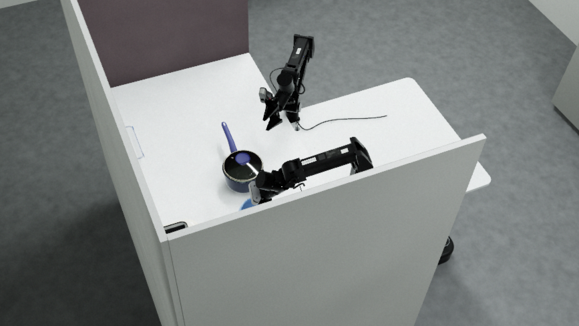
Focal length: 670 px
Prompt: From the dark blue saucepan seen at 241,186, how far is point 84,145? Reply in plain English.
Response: It's about 5.1 feet.

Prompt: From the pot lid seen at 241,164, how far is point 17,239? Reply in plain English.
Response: It's about 4.9 feet.

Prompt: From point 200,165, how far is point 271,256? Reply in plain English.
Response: It's about 4.1 feet.

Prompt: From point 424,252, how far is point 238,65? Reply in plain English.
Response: It's about 5.2 feet.

